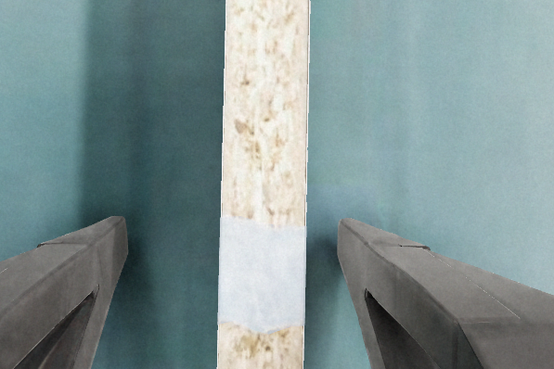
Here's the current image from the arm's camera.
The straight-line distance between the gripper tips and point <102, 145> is 4.3 centimeters.
